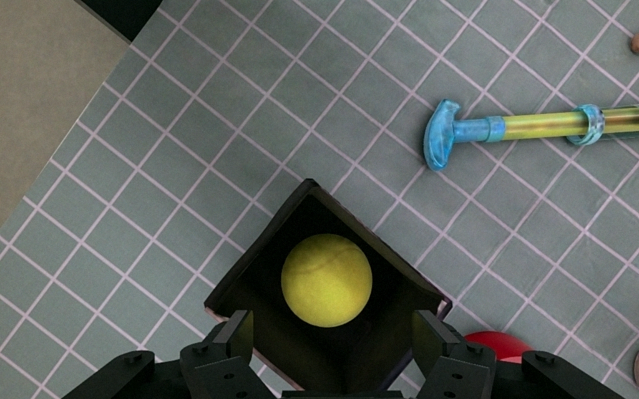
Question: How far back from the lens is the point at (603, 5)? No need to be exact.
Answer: approximately 11 in

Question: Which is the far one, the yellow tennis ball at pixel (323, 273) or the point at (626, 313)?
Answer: the point at (626, 313)

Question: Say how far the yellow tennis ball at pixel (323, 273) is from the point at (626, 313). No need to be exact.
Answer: approximately 11 in

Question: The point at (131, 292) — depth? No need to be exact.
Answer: approximately 11 in

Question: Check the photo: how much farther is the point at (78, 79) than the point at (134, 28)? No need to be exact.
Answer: approximately 24 in

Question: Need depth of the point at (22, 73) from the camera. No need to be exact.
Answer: approximately 40 in

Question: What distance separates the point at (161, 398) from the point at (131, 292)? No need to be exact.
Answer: approximately 9 in

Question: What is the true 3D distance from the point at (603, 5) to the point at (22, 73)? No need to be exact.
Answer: approximately 54 in

